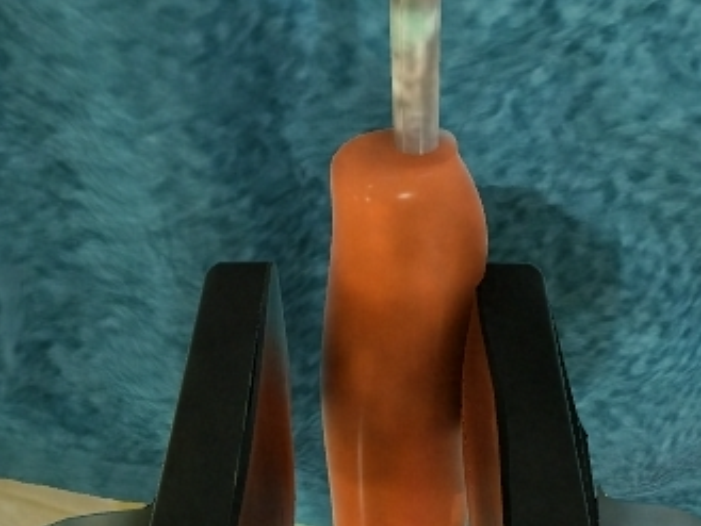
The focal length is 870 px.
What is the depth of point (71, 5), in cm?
8.9
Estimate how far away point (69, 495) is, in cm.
16.0
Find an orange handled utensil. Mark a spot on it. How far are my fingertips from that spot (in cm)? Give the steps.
Where the fingertips would meet: pixel (377, 328), depth ≈ 9.4 cm
Orange handled utensil: pixel (420, 233), depth ≈ 7.5 cm
Forward = object depth - fingertip depth = 7.5 - 9.4 = -1.9 cm
Right of the fingertips ≈ 0.4 cm
Down from the fingertips ≈ -1.0 cm
Distance = √(forward² + right² + down²) = √((-1.9)² + 0.4² + (-1.0)²) = 2.2 cm
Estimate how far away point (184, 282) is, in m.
0.11
